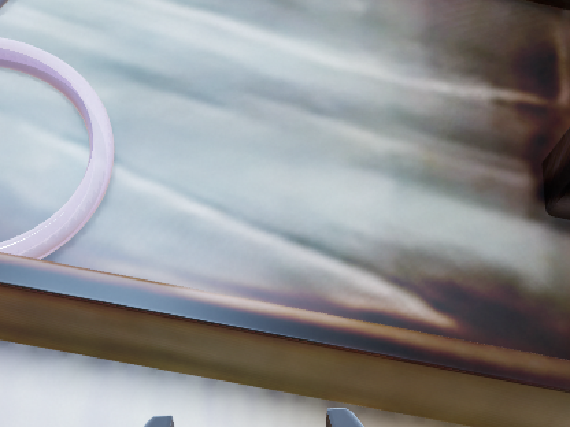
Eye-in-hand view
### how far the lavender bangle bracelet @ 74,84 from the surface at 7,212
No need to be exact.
0.04 m

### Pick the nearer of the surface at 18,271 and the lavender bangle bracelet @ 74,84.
The surface at 18,271

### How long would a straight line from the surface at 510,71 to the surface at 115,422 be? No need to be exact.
0.15 m

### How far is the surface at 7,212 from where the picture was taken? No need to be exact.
0.18 m

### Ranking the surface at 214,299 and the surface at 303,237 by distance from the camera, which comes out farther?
The surface at 303,237

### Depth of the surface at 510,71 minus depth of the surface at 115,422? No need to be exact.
0.07 m

